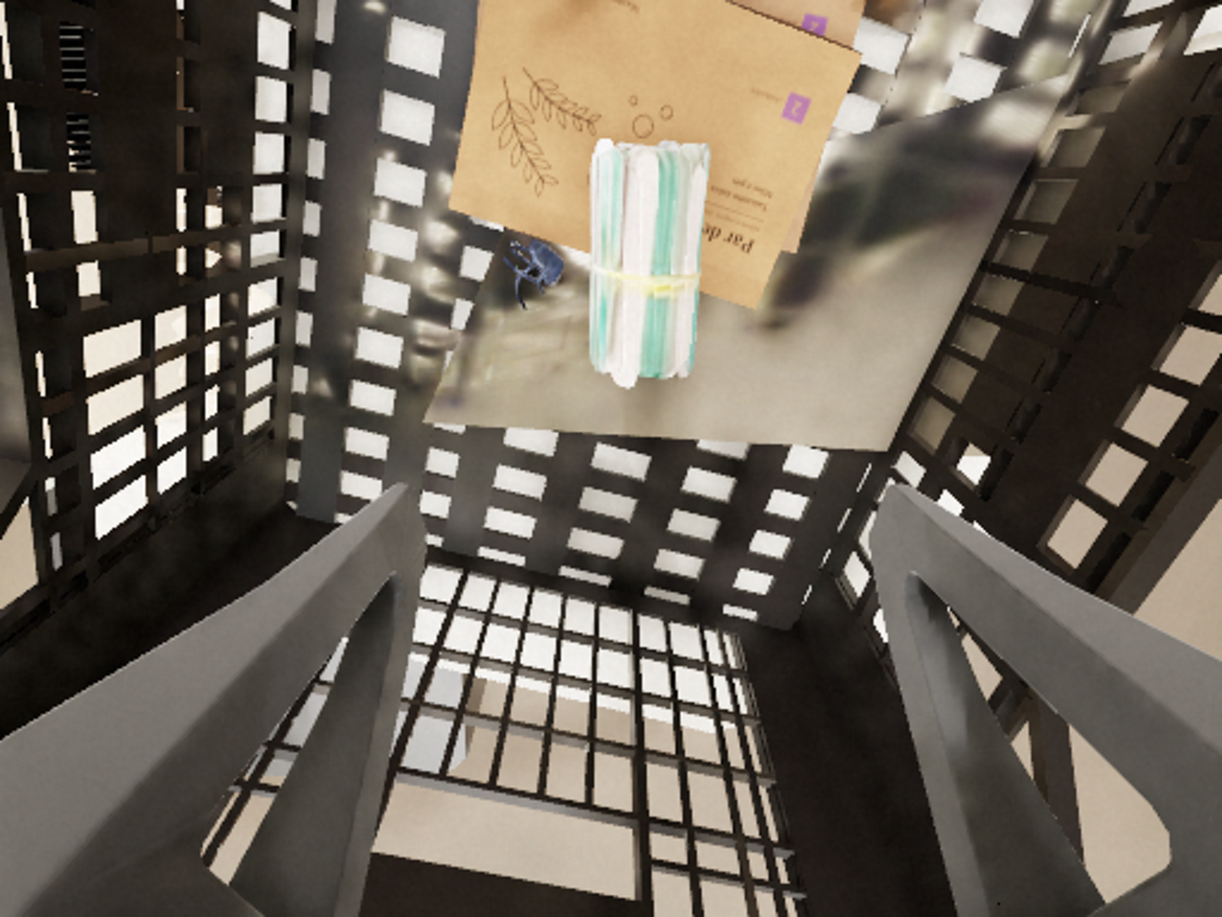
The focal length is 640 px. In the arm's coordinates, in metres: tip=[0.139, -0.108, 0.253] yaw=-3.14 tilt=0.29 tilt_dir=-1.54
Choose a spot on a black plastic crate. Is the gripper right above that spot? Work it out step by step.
Black plastic crate: pixel (998, 299)
Going straight down, the gripper lands at: (628, 298)
Gap right in the image ≈ 0.205 m
Gap up in the image ≈ -0.008 m
Image right, in the arm's axes = (cos(yaw), sin(yaw)) = (cos(-3.14), sin(-3.14)) = (-1.000, -0.002)
Image up, in the arm's axes = (-sin(yaw), cos(yaw)) = (0.002, -1.000)
Move = gap right · image right + gap up · image up = 0.205 · (-1.000, -0.002) + (-0.008) · (0.002, -1.000) = (-0.205, 0.008) m
Target = tip + move = (0.139, -0.108) + (-0.205, 0.008) = (-0.066, -0.100) m
Length of the move = √((-0.205)² + 0.008²) = 0.205 m
Lined up (within 0.02 m)? 0.205 ≥ 0.02, so no
